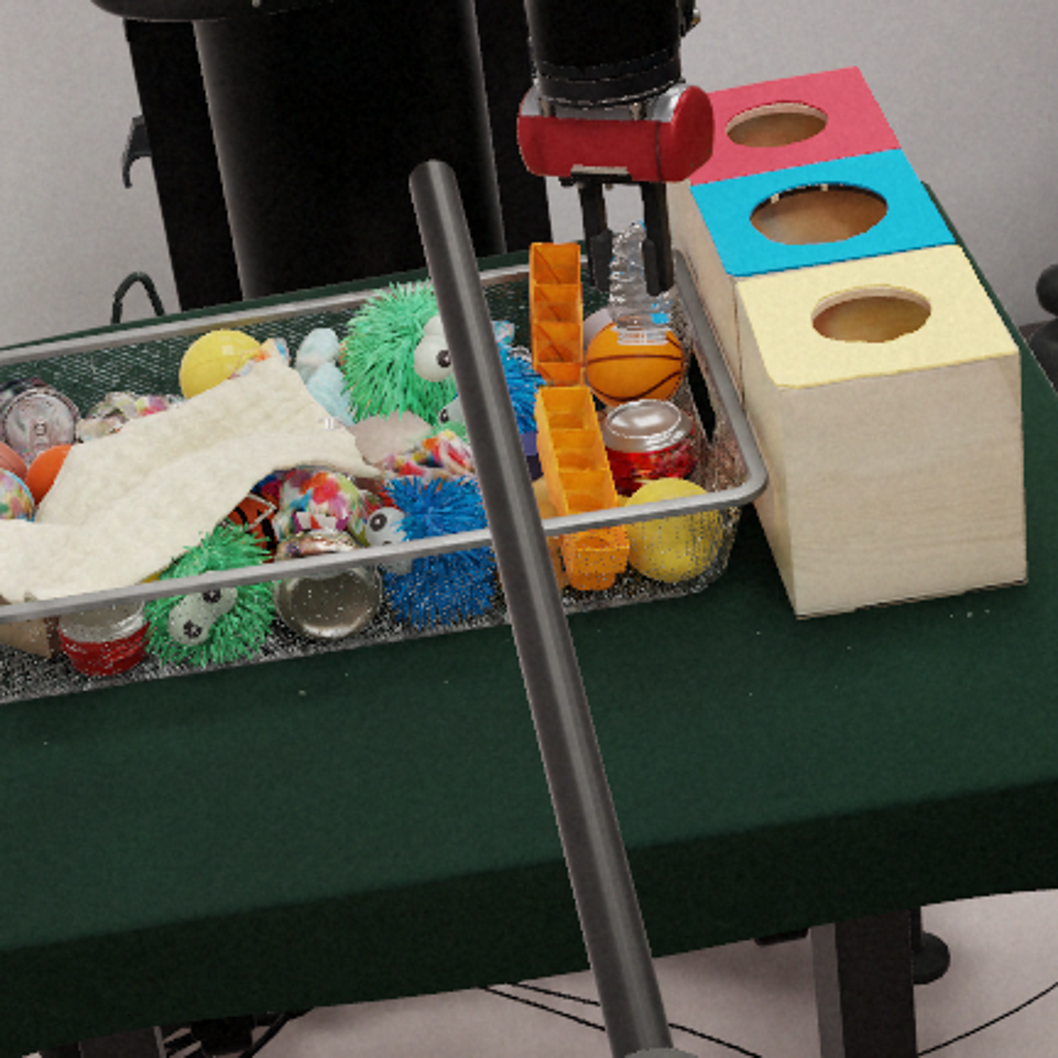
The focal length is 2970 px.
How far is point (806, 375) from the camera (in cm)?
157.7
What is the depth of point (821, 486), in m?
1.61
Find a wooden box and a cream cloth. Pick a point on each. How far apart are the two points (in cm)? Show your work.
Wooden box: pixel (892, 420), depth: about 158.6 cm
Cream cloth: pixel (150, 483), depth: about 172.7 cm
Offset in the image plane: about 40.0 cm
Depth offset = 172.7 - 158.6 = 14.1 cm
Total distance = sqrt(offset in the image plane^2 + depth offset^2) = sqrt(40.0^2 + 14.1^2) = 42.4 cm
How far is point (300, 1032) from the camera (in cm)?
254.5
